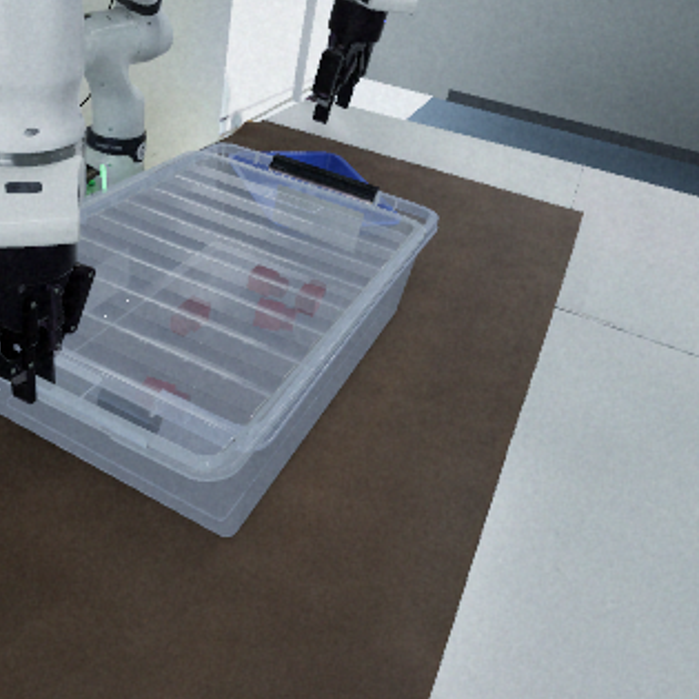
Q: Roughly how much farther back than pixel <495, 498> is pixel <558, 183>? Roughly is fine.
A: 0.89 m
Q: Roughly how much farther back than pixel <27, 154> is pixel <440, 362>? Roughly is fine.
A: 0.64 m
Q: Roughly how much farther back than pixel <54, 116> is pixel <569, 618>? Roughly is fine.
A: 0.34 m
Q: Could you estimate how far pixel <495, 529> is from the camera? Roughly is fine.
A: 0.82 m
Q: Measure how far pixel <558, 183> and pixel <569, 618> are from each other. Roughly is fine.
A: 1.23 m
